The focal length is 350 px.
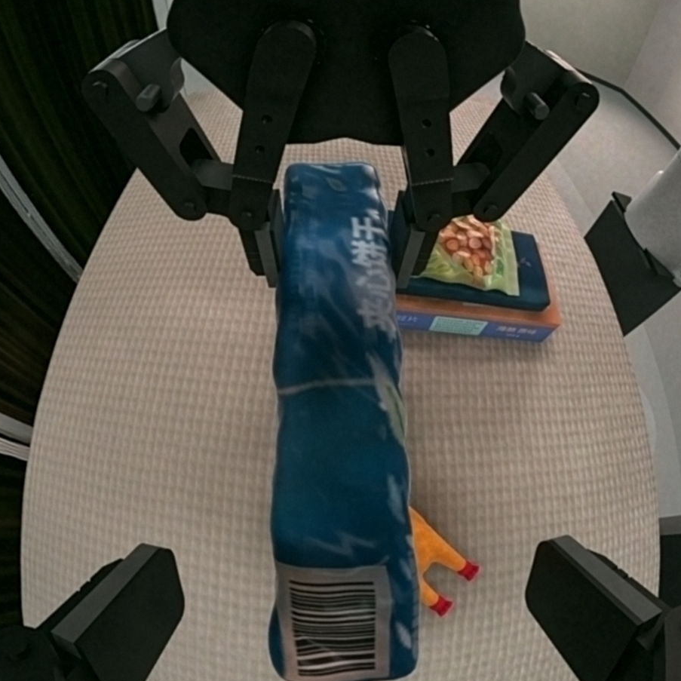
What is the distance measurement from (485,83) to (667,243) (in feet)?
1.672

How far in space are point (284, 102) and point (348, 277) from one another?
68mm

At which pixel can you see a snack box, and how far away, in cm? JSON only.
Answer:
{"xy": [439, 317], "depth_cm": 27.2}

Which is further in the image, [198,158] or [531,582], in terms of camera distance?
[198,158]

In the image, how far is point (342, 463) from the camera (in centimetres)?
9.6

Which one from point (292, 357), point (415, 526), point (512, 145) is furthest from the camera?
point (415, 526)

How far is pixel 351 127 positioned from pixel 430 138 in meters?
0.020

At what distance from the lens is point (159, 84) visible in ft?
0.211

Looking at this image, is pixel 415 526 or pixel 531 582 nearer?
pixel 531 582

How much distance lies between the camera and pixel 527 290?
0.253 meters

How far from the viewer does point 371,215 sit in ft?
0.448

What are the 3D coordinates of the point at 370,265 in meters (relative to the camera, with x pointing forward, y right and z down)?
(0.126, 0.011, -0.027)

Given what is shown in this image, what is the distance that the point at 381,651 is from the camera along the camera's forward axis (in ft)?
0.235

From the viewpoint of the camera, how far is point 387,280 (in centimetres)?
12.5

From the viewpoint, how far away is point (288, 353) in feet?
0.363

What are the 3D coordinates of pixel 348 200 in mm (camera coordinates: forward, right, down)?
(141, 4, -59)

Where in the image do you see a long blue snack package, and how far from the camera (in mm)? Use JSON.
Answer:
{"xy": [371, 629], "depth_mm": 74}

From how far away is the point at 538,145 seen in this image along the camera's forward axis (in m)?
0.076

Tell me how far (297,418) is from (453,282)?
0.634 feet
